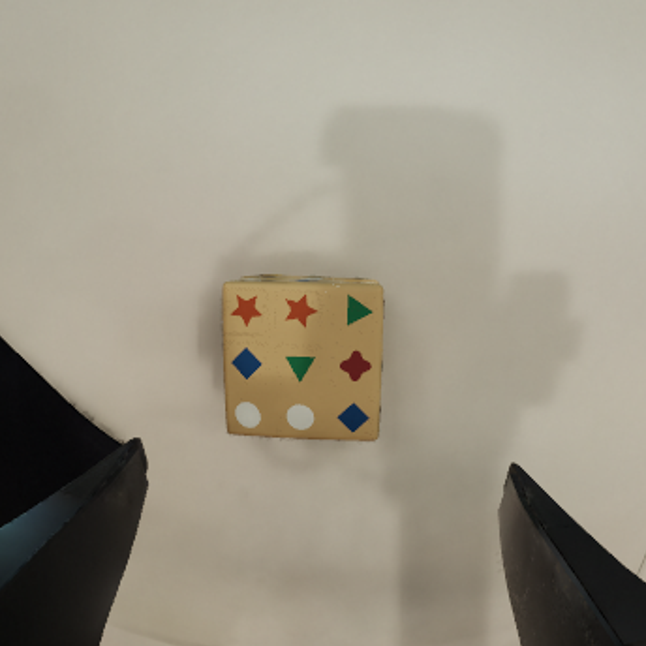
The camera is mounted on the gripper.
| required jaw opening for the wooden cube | 5.7 centimeters |
